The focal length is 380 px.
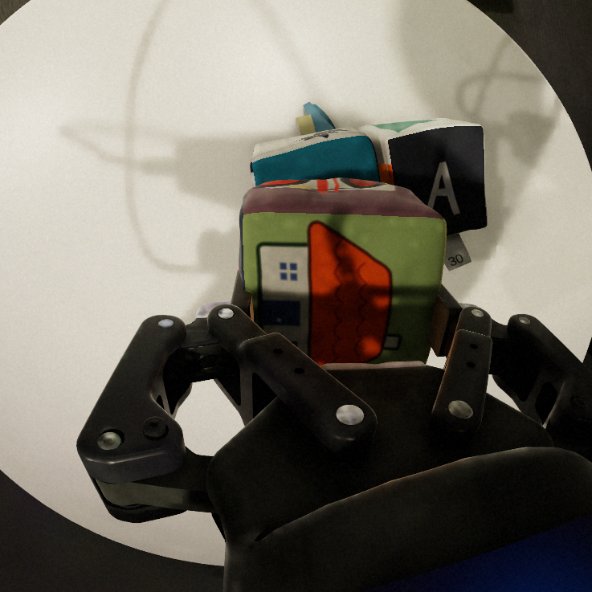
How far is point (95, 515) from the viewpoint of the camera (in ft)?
1.79

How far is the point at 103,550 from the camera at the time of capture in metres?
0.80

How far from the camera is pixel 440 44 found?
0.830 ft

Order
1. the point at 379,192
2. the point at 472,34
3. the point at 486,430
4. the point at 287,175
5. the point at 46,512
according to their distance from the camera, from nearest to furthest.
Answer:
the point at 486,430 → the point at 379,192 → the point at 287,175 → the point at 472,34 → the point at 46,512

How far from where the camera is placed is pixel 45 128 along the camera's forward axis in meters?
0.26

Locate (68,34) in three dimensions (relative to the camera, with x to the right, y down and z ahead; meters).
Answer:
(-0.187, -0.218, 0.220)

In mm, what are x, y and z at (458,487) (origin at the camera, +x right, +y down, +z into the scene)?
(19, 22, 37)

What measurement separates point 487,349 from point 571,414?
31 mm

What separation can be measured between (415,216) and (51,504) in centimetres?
77.6

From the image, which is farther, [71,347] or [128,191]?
[71,347]

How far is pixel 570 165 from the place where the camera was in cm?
31.0

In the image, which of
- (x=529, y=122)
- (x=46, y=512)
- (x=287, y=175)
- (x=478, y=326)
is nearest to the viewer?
(x=478, y=326)

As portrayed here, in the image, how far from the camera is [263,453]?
2.84 inches

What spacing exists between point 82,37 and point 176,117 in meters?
0.12

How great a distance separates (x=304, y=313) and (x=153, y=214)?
22.5 cm

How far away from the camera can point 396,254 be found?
129mm

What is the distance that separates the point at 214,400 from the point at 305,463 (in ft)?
1.20

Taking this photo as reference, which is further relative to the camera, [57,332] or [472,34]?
[57,332]

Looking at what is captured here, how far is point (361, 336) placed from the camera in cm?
14.5

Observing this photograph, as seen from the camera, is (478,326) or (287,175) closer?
(478,326)

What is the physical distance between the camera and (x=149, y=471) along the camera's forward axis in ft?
0.22

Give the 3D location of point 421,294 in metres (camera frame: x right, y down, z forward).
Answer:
(0.047, 0.000, 0.138)

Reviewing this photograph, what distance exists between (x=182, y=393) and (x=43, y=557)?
3.958 ft
